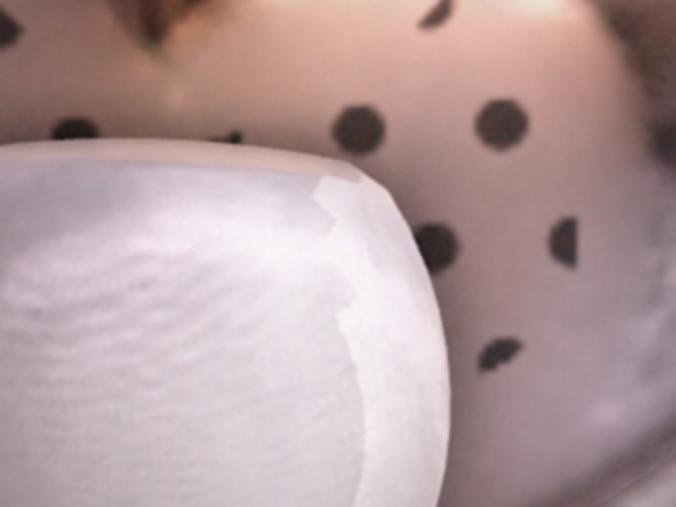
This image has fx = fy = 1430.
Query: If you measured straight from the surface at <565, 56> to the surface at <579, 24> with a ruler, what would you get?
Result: 0.5cm.
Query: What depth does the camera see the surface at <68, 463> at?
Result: 18.8cm.
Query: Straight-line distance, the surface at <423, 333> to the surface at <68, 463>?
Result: 5.2cm.
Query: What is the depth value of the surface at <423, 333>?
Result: 20.2cm.
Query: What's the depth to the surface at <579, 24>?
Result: 22.2cm.
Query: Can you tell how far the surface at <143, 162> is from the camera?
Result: 19.0cm.
